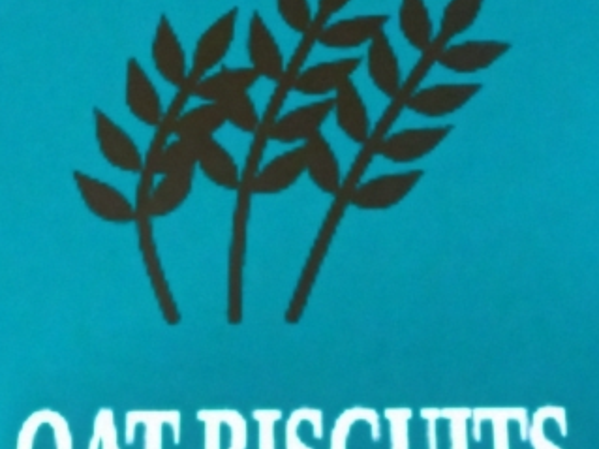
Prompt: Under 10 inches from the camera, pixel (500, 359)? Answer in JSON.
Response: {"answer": true}

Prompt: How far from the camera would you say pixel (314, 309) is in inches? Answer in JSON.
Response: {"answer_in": 5.4}

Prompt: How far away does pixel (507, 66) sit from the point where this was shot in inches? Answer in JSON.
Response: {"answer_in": 5.7}

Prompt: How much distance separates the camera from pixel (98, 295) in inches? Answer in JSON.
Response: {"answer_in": 5.4}

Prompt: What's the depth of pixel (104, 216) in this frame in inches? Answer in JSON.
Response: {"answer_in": 5.5}

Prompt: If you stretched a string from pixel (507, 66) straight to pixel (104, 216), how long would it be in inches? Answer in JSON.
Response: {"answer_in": 1.8}

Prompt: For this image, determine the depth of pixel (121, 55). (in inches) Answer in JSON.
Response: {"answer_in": 5.7}

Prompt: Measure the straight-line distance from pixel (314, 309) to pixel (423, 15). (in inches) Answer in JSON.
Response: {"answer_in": 1.4}

